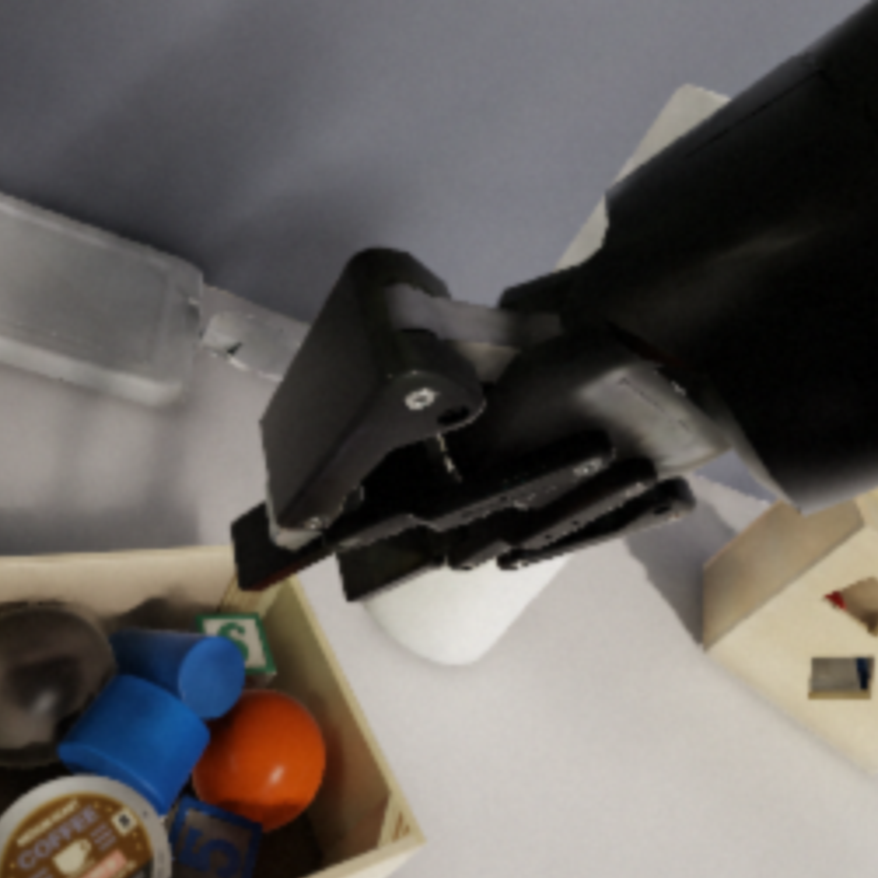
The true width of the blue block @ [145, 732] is 3.8 cm.
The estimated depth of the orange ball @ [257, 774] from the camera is 22.2 cm.
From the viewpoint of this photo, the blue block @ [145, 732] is 20.7 cm away.
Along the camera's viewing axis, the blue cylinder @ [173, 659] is 22.8 cm out.
